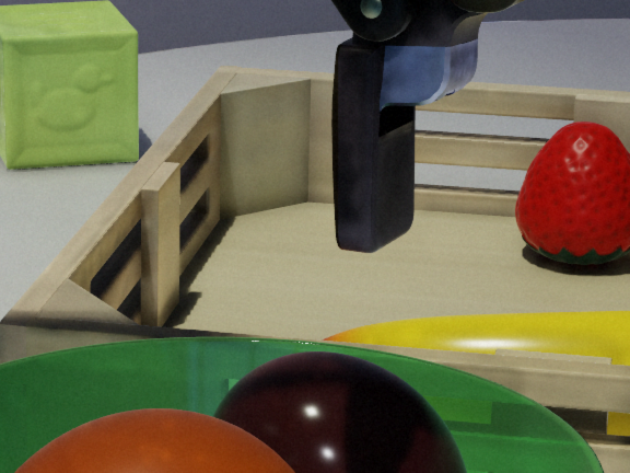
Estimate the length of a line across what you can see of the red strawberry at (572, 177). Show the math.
Physical size ≈ 4.8 cm
Edges: (572, 122), (572, 263)
Size in pixels = 263 - 122 = 141 px
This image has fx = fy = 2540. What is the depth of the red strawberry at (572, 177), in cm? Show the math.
Depth = focal length * physical size / size in pixels = 2540 * 4.8 / 141 = 86.5 cm
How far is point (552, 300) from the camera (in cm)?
84.1
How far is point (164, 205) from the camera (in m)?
0.805
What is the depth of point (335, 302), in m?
0.837
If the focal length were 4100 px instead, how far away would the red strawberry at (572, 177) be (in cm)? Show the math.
Depth = focal length * physical size / size in pixels = 4100 * 4.8 / 141 = 139.6 cm
